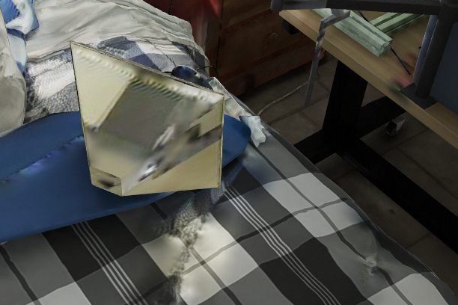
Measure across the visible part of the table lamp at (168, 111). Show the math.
Real size ≈ 24.8 cm
Edges: (80, 119), (224, 107)
Size in pixels = sqrt((224 - 80)^2 + (119 - 107)^2) = 144 px
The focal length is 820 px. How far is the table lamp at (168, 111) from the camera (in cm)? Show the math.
Distance from the camera = focal length * real size / size in pixels = 820 * 24.8 / 144 = 141.2 cm
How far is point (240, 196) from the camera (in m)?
1.619
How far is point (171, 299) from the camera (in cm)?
143.5
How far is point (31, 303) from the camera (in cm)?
141.6
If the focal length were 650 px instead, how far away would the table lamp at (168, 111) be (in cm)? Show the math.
Distance from the camera = focal length * real size / size in pixels = 650 * 24.8 / 144 = 111.9 cm
